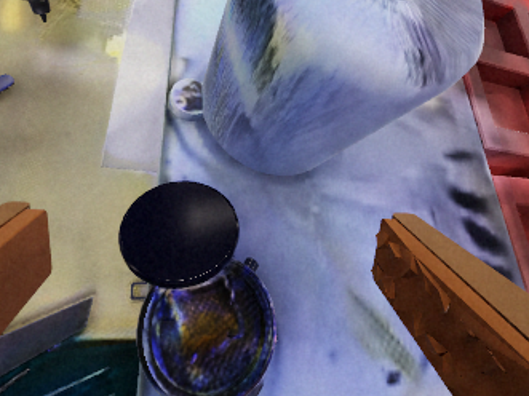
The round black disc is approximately 4 centimeters in width.
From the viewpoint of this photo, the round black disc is 13 centimeters away.
